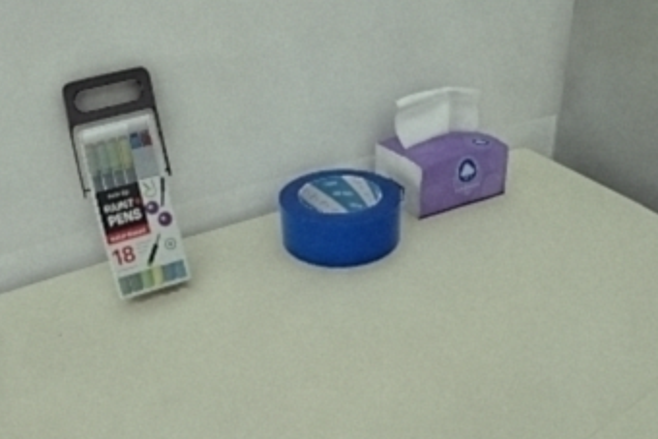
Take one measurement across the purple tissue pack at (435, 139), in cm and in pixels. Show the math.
Actual span ≈ 13.1 cm
Edge pixels: (421, 92), (457, 208)
Span in pixels = √((457 − 421)² + (208 − 92)²) = 121 px
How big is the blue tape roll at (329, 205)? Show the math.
Actual span ≈ 11.1 cm
Edge pixels: (280, 218), (400, 218)
Span in pixels = 400 − 280 = 120 px
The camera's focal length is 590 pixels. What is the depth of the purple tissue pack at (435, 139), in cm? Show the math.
Depth = focal length × actual span ÷ span in pixels = 590 × 13.1 ÷ 121 = 63.9 cm
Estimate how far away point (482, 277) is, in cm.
52.7
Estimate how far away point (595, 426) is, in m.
0.37
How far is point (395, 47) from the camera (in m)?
0.62
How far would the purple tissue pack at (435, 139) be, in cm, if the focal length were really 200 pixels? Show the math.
Depth = focal length × actual span ÷ span in pixels = 200 × 13.1 ÷ 121 = 21.7 cm
